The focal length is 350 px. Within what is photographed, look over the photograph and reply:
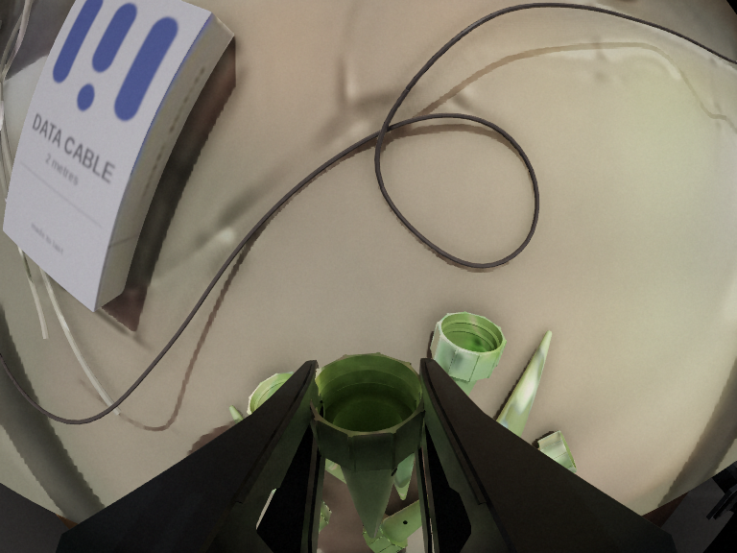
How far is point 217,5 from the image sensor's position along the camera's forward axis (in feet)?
0.372

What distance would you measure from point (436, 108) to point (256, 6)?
9.3cm

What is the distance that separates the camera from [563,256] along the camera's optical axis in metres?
0.155

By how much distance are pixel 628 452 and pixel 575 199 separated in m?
0.232

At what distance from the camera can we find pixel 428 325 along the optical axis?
164 millimetres

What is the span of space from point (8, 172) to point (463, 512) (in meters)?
0.285

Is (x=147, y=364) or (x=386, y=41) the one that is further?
(x=147, y=364)

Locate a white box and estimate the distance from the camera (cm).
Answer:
[83, 206], 11.3 cm

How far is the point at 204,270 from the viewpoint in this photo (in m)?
0.153

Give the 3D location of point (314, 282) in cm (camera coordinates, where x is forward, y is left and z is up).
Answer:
(15.6, 2.4, -0.3)

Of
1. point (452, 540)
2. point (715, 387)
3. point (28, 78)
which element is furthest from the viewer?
point (715, 387)

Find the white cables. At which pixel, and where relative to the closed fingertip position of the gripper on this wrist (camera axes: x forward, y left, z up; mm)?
(71, 341), offset (53, 176, -9)

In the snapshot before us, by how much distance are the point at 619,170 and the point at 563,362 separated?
0.111 meters

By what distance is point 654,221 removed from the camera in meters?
0.150

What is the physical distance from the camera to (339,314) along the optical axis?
16.1 centimetres

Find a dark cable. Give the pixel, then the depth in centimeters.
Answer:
(536,204), 14.4 centimeters

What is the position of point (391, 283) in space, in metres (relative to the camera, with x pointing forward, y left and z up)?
(0.157, -0.010, -0.003)

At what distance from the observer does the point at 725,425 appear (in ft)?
0.742

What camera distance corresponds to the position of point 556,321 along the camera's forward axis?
0.547 feet

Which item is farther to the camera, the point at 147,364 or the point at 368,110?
the point at 147,364
